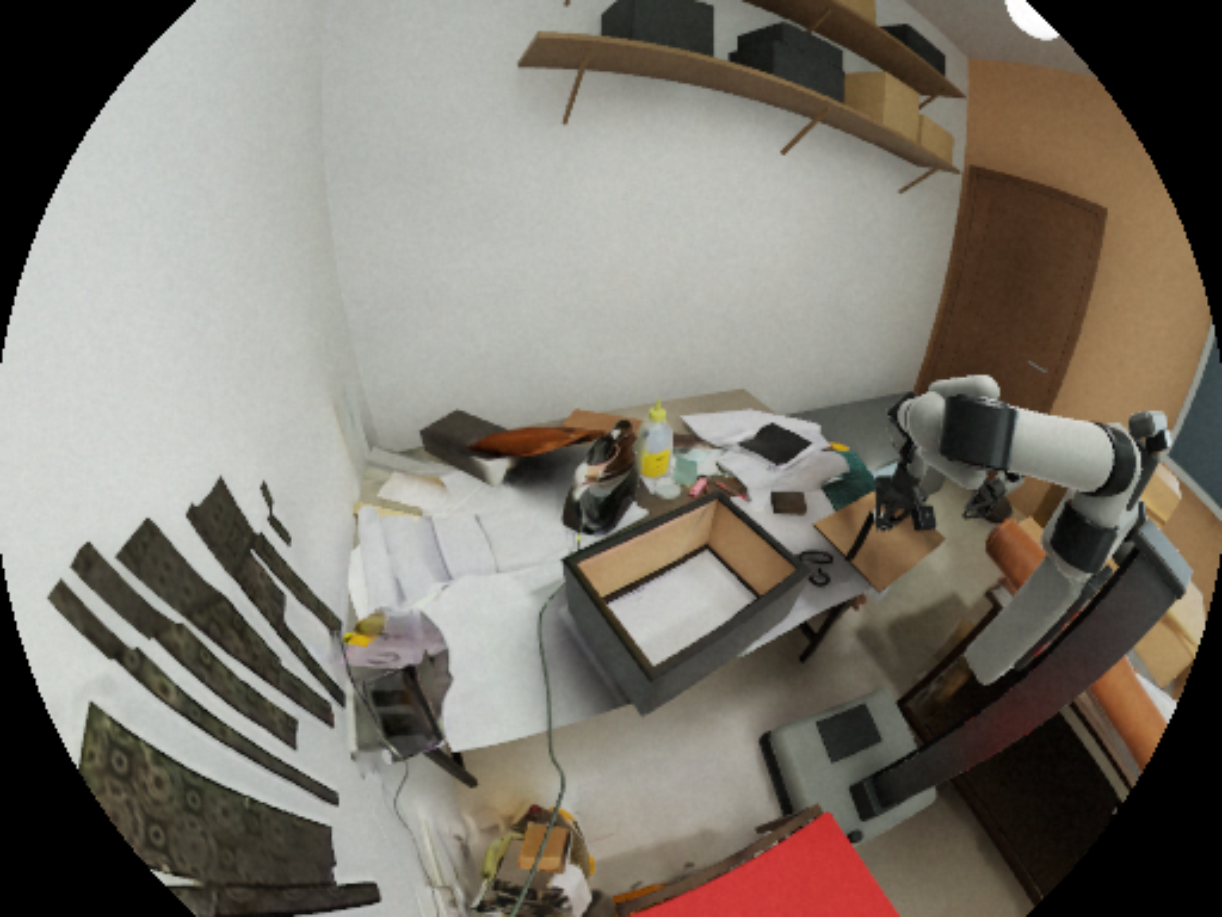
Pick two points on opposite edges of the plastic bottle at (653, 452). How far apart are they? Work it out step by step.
Real size ≈ 14.7 cm
Edge pixels: (653, 423), (653, 477)
Size in the image = 477 − 423 = 54 px
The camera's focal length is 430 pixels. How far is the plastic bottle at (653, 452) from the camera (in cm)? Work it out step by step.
Distance = focal length × real size / size in the image = 430 × 14.7 / 54 = 117.1 cm
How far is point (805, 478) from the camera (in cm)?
111.2
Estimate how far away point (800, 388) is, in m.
2.101
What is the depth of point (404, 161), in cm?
95.1
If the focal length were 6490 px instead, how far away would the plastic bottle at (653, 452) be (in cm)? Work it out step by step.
Distance = focal length × real size / size in the image = 6490 × 14.7 / 54 = 1766.7 cm
